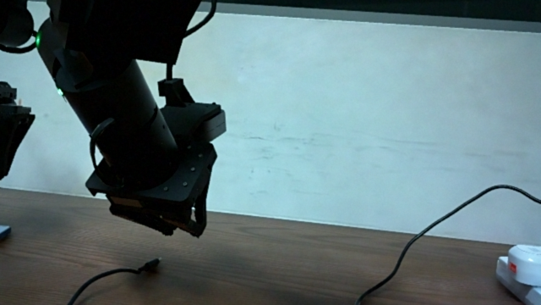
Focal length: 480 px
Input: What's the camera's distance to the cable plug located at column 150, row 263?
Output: about 527 mm
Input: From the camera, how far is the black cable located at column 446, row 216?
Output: about 575 mm
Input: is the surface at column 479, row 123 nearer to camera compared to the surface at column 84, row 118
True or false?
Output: false
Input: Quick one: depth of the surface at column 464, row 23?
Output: about 849 mm
